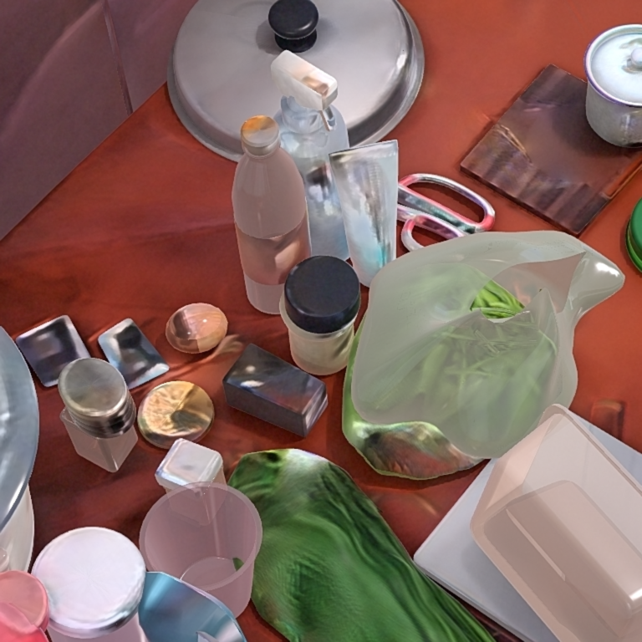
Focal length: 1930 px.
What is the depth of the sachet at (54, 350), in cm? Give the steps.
Real span ~ 5.0 cm
Edge pixels: (30, 364), (79, 336)
Apparent span = sqrt((79 - 30)**2 + (364 - 336)**2) = 56 px
Depth = focal length * real span / apparent span = 1930 * 5.0 / 56 = 172.3 cm
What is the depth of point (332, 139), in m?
1.61
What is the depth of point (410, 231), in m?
1.75
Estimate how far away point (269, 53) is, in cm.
182.3
